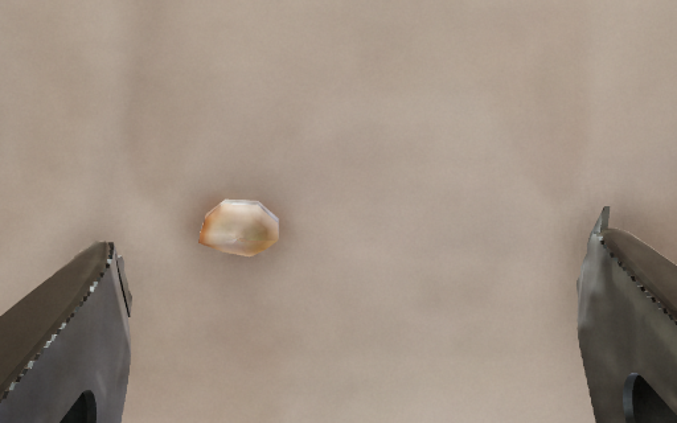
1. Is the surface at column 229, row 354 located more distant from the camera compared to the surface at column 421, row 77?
Yes.
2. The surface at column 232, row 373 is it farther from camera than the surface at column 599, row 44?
Yes.
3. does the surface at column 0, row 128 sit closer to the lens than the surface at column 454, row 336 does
Yes.
